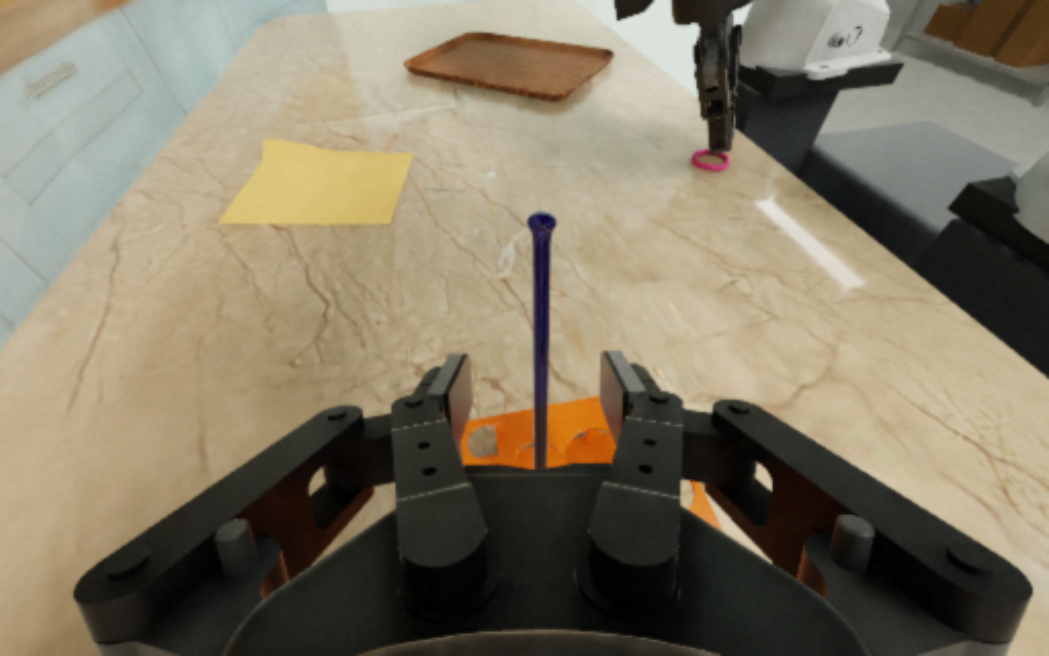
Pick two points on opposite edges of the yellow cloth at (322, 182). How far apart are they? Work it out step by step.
True size ≈ 17.1 cm
Edge pixels: (248, 181), (403, 184)
Apparent size = √((403 − 248)² + (184 − 181)²) = 155 px
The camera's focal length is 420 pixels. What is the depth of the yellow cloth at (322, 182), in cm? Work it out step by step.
Depth = focal length × true size / apparent size = 420 × 17.1 / 155 = 46.3 cm
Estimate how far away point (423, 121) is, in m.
0.553
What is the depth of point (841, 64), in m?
0.585
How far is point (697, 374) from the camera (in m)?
0.280
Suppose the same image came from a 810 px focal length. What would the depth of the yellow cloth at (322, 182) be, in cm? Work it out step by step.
Depth = focal length × true size / apparent size = 810 × 17.1 / 155 = 89.4 cm
